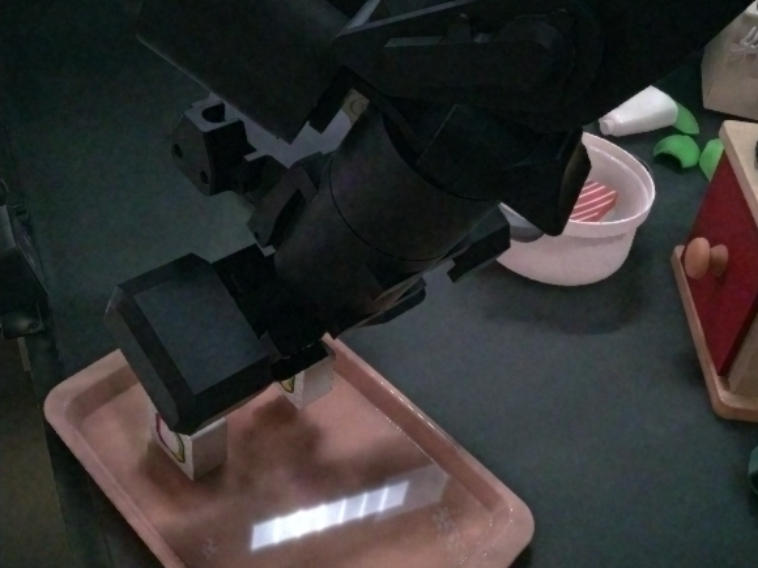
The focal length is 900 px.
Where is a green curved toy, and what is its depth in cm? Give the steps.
Position in the image: (686, 152)
Edge pixels: (660, 141), (698, 157)
Size in pixels = √((698 − 660)² + (157 − 141)²) = 41 px
Physical size ≈ 3.3 cm
Depth = focal length × physical size / size in pixels = 900 × 3.3 / 41 = 72.4 cm
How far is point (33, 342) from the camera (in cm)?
49.1
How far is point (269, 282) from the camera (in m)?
0.365
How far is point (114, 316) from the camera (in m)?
0.338
